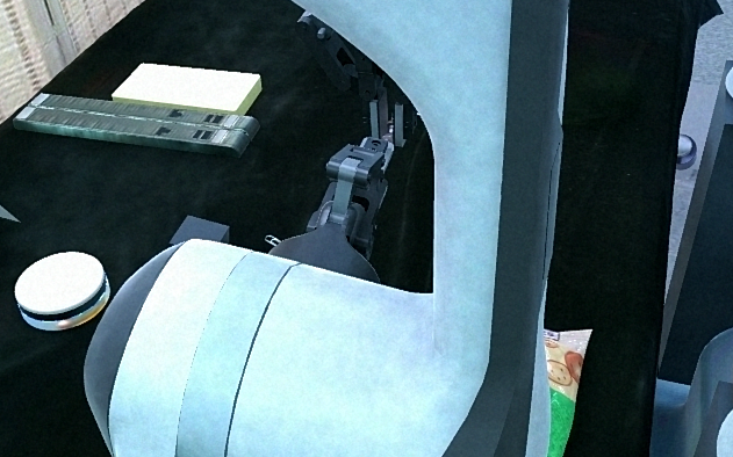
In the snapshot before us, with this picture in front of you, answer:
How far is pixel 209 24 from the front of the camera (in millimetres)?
1127

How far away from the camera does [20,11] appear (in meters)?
1.211

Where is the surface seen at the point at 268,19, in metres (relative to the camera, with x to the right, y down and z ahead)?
(-0.129, -0.278, 1.132)

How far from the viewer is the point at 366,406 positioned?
0.298 metres

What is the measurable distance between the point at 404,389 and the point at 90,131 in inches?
28.01

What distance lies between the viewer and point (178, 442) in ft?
1.027

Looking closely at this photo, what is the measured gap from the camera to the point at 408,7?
21.7cm

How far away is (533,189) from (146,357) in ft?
0.503

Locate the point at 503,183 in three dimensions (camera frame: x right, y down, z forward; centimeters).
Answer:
(3.9, -1.3, 24.5)

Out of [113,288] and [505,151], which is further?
[113,288]

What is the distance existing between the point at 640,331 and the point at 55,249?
515 millimetres

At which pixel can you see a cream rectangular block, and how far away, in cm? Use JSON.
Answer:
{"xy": [186, 81], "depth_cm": 97.2}

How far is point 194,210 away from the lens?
0.818 m

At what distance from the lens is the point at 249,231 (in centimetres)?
79.0

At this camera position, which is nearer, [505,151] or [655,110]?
[505,151]

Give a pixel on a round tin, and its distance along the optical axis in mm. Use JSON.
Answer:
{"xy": [78, 321], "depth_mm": 701}

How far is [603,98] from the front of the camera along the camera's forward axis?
944 millimetres

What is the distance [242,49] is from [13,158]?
0.315 m

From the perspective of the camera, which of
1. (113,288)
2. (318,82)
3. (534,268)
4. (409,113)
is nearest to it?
(534,268)
